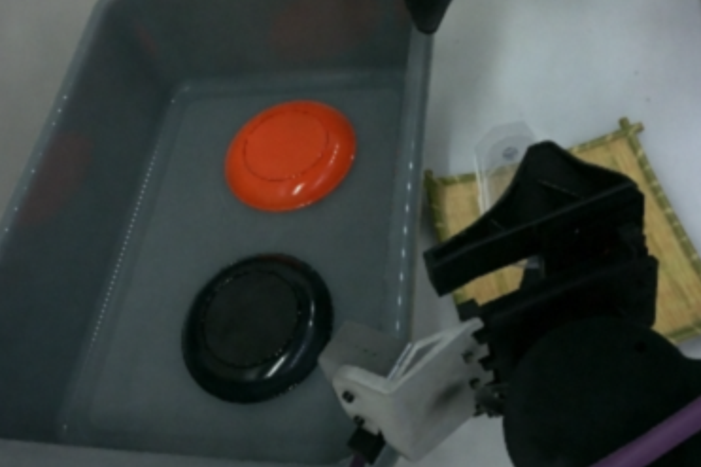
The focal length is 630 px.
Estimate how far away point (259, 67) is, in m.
0.769
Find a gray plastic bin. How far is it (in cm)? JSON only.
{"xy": [95, 399], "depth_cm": 60.4}
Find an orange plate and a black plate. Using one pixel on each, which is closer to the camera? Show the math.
Orange plate: at (280, 161), depth ≈ 68.7 cm
Black plate: at (290, 318), depth ≈ 58.5 cm
Comparison: 58.5 < 68.7
Closer to the camera: black plate
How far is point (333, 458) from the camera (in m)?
0.530
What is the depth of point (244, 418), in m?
0.564
